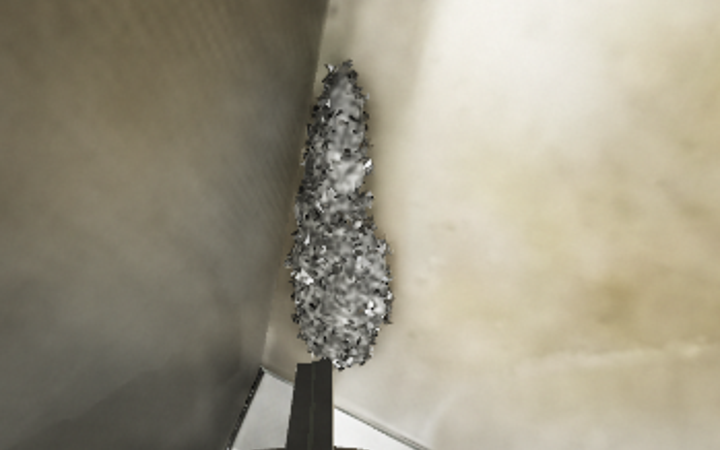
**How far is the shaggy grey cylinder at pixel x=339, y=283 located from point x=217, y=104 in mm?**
107 mm

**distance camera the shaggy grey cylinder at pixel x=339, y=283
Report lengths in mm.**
195 mm

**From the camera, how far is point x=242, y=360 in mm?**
222 mm

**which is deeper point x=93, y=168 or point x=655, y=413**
point x=655, y=413

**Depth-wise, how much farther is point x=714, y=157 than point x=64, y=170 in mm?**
75 mm

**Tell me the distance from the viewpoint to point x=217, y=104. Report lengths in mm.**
120 mm

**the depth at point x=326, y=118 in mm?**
169 mm

